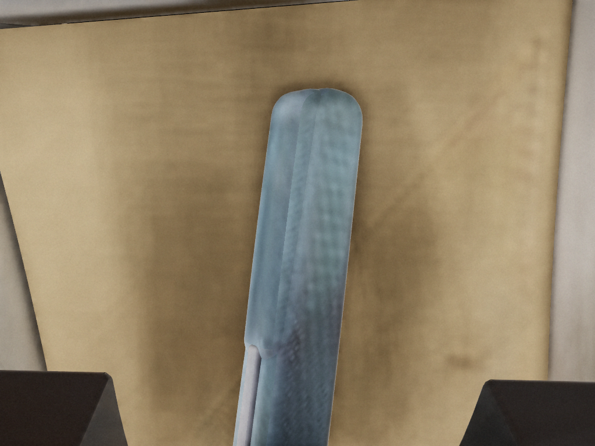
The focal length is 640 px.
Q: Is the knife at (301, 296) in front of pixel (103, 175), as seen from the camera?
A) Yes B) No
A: A)
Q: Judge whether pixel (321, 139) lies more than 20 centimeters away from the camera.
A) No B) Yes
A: A)
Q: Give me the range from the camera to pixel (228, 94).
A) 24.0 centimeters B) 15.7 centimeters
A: B)
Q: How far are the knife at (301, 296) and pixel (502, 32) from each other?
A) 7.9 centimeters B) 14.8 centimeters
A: A)
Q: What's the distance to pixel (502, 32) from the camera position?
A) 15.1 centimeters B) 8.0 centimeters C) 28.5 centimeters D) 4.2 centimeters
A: A)
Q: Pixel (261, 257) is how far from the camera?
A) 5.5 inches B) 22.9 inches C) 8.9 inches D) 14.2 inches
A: A)
